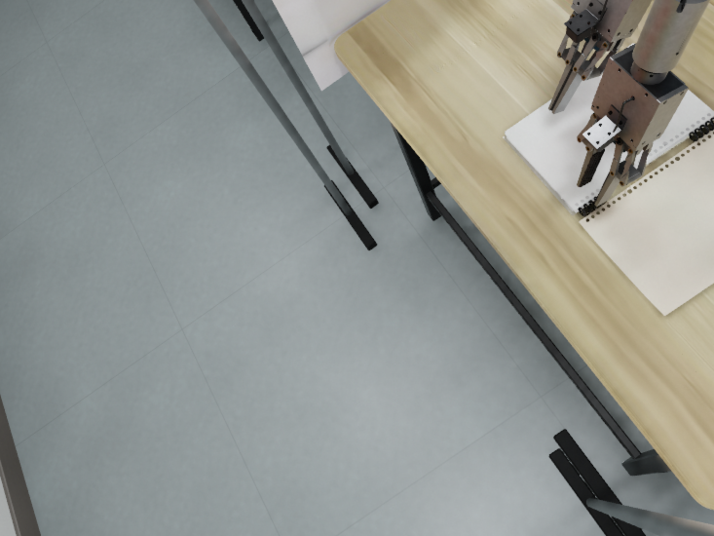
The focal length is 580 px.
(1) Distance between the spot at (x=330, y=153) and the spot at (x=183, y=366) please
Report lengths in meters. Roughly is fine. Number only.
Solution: 0.8
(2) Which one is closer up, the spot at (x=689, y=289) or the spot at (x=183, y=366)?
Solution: spot at (x=689, y=289)
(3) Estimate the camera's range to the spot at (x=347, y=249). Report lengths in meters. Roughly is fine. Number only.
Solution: 1.8
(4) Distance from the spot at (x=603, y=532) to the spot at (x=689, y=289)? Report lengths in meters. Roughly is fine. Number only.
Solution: 0.8
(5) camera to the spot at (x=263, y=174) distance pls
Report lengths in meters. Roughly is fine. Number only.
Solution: 2.0
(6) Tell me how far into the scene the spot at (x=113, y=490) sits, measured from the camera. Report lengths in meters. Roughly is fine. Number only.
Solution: 1.8
